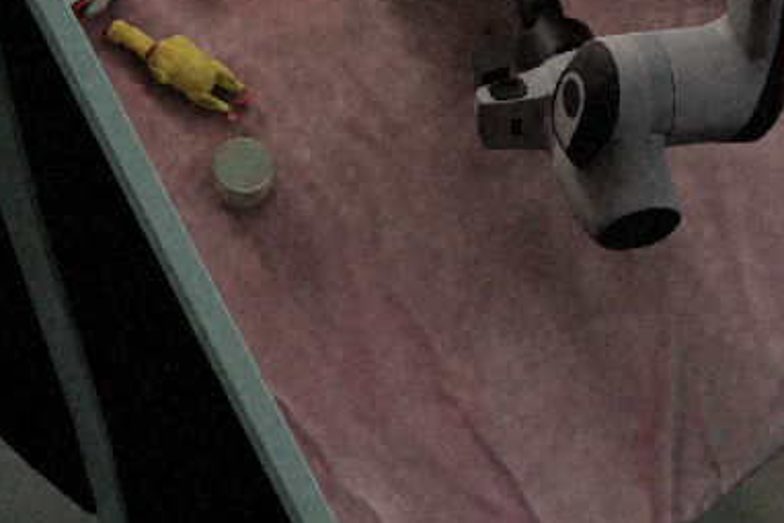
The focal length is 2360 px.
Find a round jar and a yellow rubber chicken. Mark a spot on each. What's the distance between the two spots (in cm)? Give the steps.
Round jar: pixel (241, 161), depth ≈ 211.1 cm
Yellow rubber chicken: pixel (177, 60), depth ≈ 215.7 cm
Offset in the image plane ≈ 10.7 cm
Depth offset = 215.7 − 211.1 = 4.6 cm
Total distance = √(offset in the image plane² + depth offset²) = √(10.7² + 4.6²) = 11.6 cm
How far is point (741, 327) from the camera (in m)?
2.074
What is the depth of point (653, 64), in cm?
188.4
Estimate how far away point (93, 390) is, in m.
2.075
